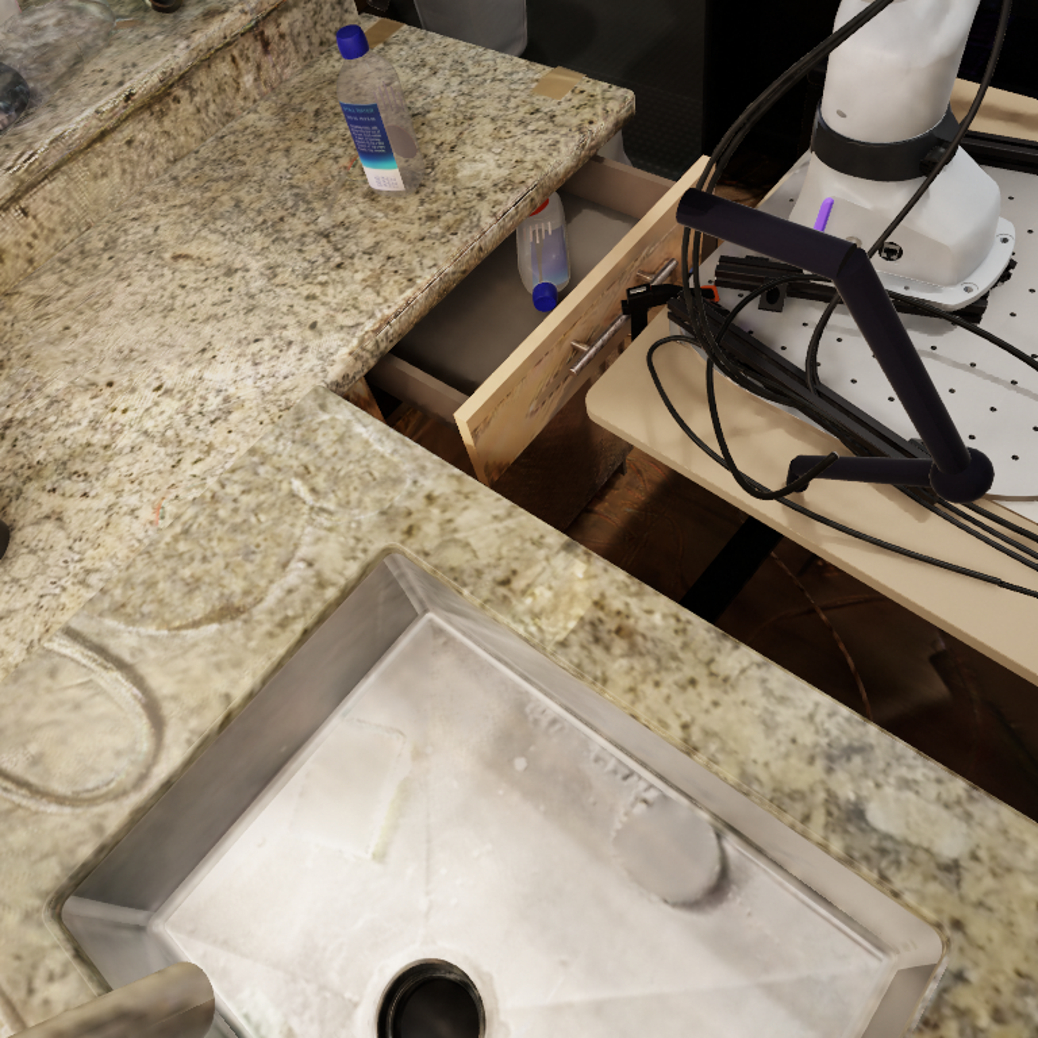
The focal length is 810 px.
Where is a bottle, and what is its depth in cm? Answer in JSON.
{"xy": [376, 77], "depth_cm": 86.1}
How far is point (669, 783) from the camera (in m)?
0.71
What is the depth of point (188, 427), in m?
0.83
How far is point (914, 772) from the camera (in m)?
0.55
